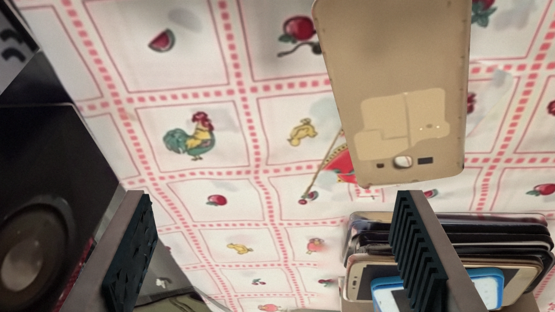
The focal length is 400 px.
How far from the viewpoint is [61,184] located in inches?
10.52

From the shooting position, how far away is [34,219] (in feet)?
0.797

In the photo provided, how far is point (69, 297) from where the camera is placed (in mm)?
106

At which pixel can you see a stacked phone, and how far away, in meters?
(515, 240), 0.312 meters

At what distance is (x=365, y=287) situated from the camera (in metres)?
0.355

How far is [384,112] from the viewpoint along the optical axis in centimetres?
25.7

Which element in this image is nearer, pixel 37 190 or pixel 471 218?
pixel 37 190

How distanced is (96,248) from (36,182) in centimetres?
15.5

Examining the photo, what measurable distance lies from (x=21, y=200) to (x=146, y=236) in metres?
0.136

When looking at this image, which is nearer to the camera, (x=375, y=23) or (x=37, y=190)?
(x=375, y=23)

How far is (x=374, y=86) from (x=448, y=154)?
0.267 feet

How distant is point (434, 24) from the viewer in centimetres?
21.1

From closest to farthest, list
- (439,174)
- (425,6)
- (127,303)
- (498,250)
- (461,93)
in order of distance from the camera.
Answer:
(127,303) → (425,6) → (461,93) → (439,174) → (498,250)

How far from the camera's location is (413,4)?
0.203 metres

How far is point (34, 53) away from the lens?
241 millimetres

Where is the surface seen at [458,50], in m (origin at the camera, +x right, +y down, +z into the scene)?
(0.099, -0.057, 0.220)

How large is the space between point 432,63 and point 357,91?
0.045 meters

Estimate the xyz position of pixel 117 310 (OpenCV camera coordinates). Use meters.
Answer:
(-0.046, 0.045, 0.117)
